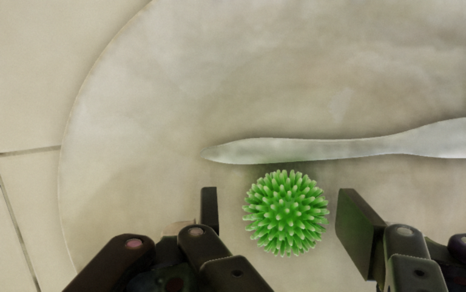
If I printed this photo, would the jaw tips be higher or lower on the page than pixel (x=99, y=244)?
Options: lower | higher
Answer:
higher
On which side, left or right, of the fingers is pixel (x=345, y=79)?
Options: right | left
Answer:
right
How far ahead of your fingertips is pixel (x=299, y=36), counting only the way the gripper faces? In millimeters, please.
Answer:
8 mm.
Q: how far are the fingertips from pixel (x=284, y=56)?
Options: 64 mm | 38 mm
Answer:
64 mm
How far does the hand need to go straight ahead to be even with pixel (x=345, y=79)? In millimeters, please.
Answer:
11 mm.
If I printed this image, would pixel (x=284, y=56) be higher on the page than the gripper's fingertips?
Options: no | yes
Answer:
yes
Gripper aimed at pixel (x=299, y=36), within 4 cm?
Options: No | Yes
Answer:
No
